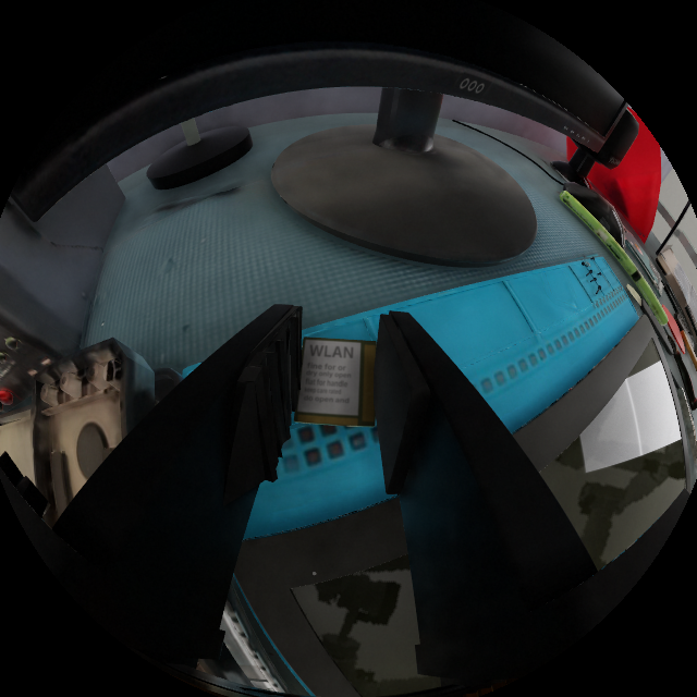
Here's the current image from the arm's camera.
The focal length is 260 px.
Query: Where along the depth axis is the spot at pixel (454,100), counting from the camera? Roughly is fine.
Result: I'd estimate 25 cm.
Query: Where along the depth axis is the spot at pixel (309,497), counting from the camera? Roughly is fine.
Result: I'd estimate 8 cm.
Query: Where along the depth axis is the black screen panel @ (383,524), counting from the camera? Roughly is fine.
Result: I'd estimate 7 cm.
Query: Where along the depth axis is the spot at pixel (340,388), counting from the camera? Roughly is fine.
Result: I'd estimate 8 cm.
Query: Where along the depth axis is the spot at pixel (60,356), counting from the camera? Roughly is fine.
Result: I'd estimate 8 cm.
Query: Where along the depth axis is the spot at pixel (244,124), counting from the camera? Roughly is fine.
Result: I'd estimate 22 cm.
